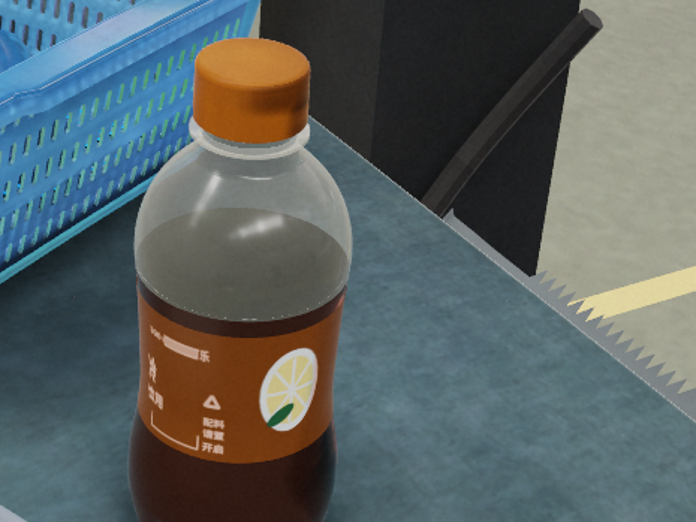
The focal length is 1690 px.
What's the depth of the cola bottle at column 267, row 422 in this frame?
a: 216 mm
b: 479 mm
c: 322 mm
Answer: b: 479 mm
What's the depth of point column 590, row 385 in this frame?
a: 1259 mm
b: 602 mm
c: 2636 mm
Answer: b: 602 mm
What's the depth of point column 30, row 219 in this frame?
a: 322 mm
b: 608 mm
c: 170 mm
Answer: b: 608 mm
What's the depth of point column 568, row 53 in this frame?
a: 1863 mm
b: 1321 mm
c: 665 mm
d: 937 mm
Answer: d: 937 mm
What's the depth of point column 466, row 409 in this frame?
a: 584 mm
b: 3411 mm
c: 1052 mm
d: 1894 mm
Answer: a: 584 mm
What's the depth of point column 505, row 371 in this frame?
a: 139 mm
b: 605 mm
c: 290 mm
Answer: b: 605 mm
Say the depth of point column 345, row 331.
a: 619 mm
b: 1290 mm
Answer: a: 619 mm
